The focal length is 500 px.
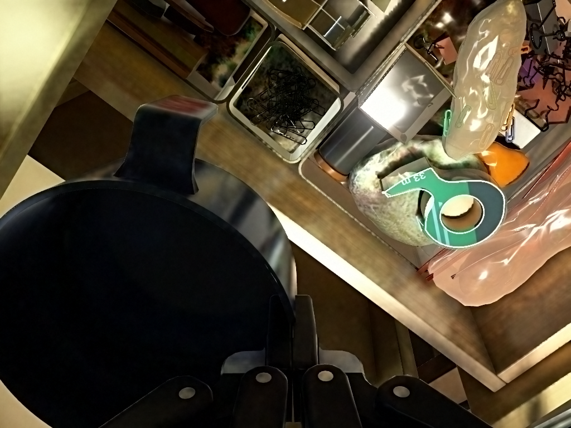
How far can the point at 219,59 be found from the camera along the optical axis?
398 millimetres

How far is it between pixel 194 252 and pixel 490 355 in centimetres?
29.1

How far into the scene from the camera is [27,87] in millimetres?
236

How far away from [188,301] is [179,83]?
0.218 meters

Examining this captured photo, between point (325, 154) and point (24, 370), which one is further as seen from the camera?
point (325, 154)

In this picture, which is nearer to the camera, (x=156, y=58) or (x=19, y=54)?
(x=19, y=54)

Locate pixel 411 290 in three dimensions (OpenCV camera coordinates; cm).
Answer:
(9.7, 5.9, 38.6)

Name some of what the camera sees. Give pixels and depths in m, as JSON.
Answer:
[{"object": "dark grey cylinder", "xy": [339, 157], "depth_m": 0.401}, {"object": "tape dispenser", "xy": [480, 208], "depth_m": 0.375}]

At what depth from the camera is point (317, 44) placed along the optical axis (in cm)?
40.5

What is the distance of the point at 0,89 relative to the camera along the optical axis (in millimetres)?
237

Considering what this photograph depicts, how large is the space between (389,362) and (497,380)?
3.13 inches

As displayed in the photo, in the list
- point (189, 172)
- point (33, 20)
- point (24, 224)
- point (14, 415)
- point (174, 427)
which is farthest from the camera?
point (14, 415)

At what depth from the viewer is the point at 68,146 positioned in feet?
1.155

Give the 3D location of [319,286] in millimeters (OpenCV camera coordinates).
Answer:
(30, 65, 446)

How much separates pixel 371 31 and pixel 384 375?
272 mm

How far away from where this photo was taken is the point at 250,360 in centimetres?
14.1

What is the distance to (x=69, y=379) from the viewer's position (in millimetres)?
194

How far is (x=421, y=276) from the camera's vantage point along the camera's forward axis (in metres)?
0.426
